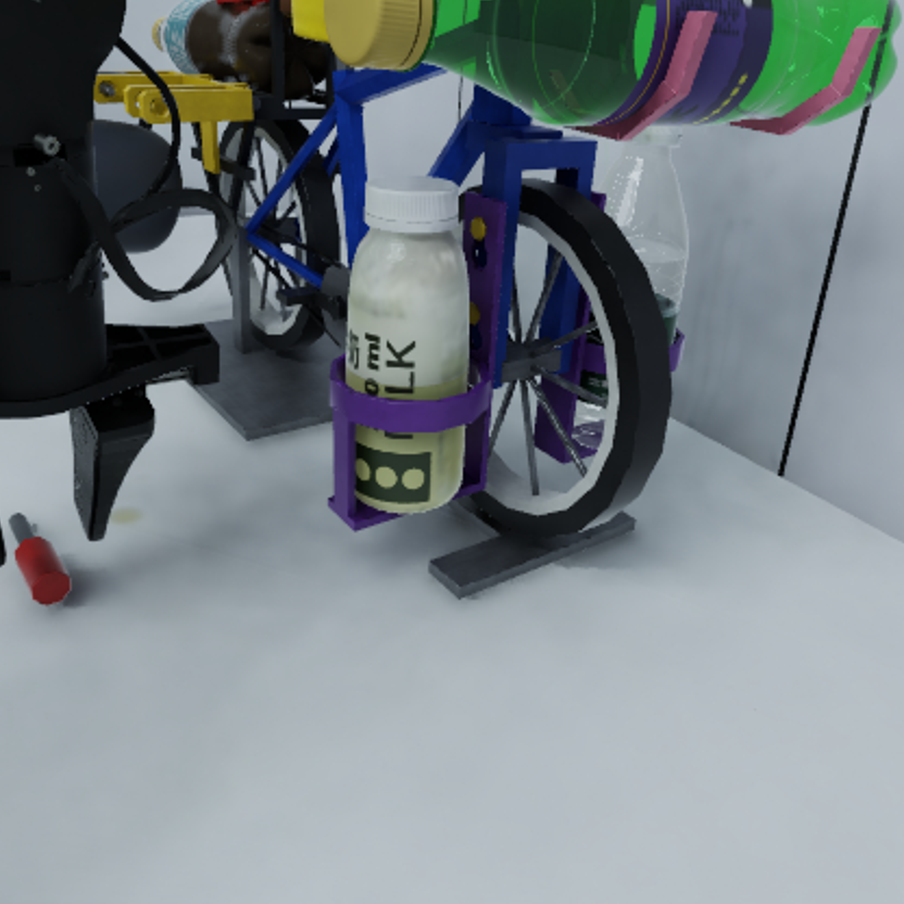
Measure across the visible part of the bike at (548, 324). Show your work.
Actual span ≈ 21.3 cm
Opposite edges: (547, 128), (550, 562)
Span in pixels = sqrt((550 - 547)^2 + (562 - 128)^2) = 434 px
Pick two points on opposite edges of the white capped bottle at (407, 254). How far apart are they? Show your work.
Actual span ≈ 9.3 cm
Opposite edges: (407, 176), (407, 399)
Span in pixels = 399 - 176 = 223 px
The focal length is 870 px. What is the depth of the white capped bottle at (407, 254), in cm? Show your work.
Distance = focal length * actual span / span in pixels = 870 * 9.3 / 223 = 36.3 cm
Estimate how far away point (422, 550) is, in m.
0.449
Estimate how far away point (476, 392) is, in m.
0.377
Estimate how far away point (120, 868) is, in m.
0.275
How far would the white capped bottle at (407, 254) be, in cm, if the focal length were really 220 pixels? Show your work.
Distance = focal length * actual span / span in pixels = 220 * 9.3 / 223 = 9.2 cm
